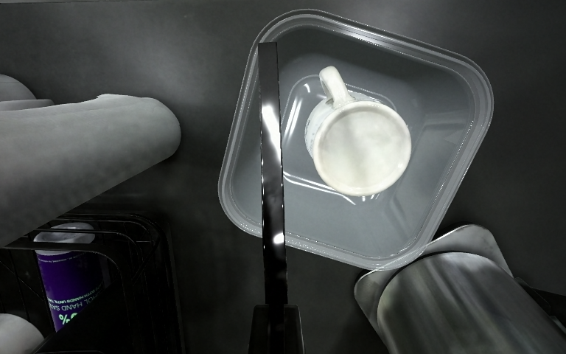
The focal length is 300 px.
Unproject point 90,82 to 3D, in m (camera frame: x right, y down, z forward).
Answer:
(-0.201, -0.098, 0.310)

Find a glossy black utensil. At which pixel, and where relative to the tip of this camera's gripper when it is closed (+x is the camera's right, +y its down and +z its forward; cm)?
(269, 244), offset (-0.3, -3.5, -0.5)

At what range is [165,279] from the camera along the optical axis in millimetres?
357

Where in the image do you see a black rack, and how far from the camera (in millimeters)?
(106, 253), 223 millimeters

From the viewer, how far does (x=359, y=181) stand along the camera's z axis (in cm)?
23.1

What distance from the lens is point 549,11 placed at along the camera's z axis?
267 millimetres

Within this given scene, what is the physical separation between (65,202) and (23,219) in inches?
1.10

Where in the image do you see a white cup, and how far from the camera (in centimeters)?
[376, 141], 22.2 centimeters

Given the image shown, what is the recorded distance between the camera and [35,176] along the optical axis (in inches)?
5.74

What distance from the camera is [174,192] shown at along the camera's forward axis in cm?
34.0

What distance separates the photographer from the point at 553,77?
282mm

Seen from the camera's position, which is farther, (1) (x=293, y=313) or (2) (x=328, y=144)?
(2) (x=328, y=144)

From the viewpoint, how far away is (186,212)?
0.346m

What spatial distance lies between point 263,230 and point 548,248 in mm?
372

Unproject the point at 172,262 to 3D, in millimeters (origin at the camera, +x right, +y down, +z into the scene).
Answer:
(-127, 98, 340)

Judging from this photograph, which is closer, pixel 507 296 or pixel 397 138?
pixel 397 138

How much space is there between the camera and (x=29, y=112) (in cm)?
17.1

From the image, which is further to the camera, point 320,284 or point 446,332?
point 320,284

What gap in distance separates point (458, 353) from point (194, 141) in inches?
11.86

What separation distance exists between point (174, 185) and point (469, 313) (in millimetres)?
308
